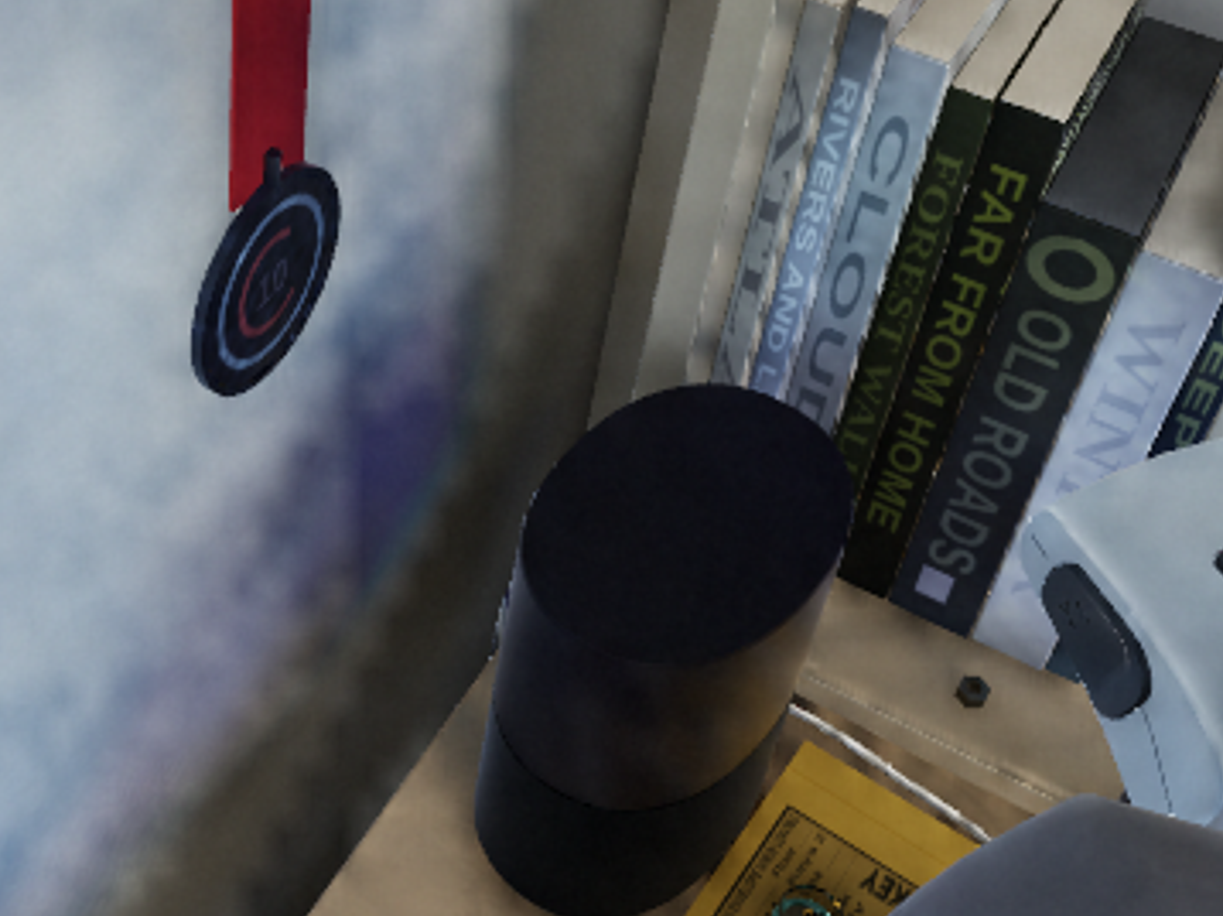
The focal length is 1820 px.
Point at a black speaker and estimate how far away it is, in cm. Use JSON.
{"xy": [589, 716], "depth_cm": 59.1}
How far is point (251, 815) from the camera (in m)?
0.850
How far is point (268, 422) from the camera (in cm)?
68.8
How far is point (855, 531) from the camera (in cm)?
76.5
